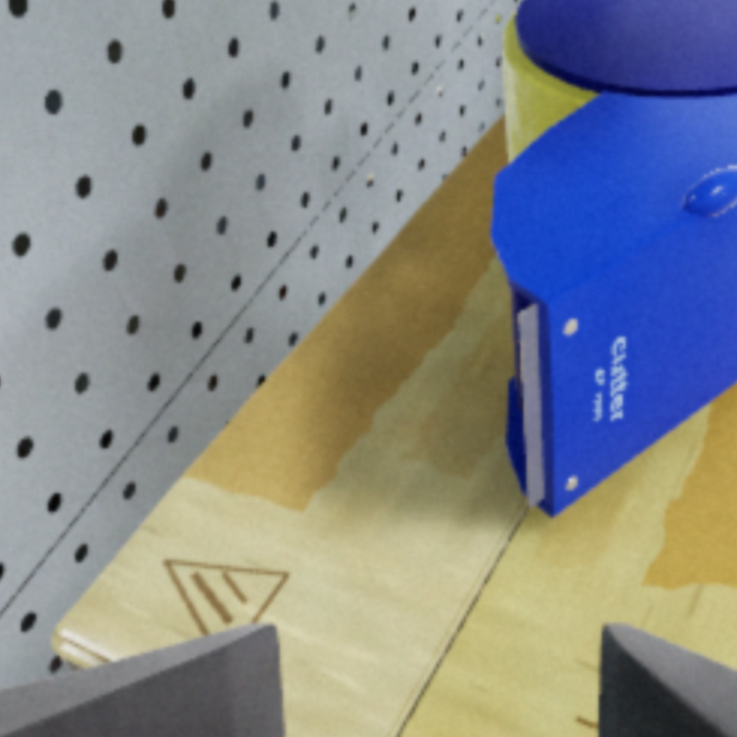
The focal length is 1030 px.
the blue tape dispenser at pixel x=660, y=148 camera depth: 20 cm.
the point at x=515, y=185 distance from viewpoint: 20 cm.
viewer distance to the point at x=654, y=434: 22 cm.
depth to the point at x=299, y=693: 20 cm.
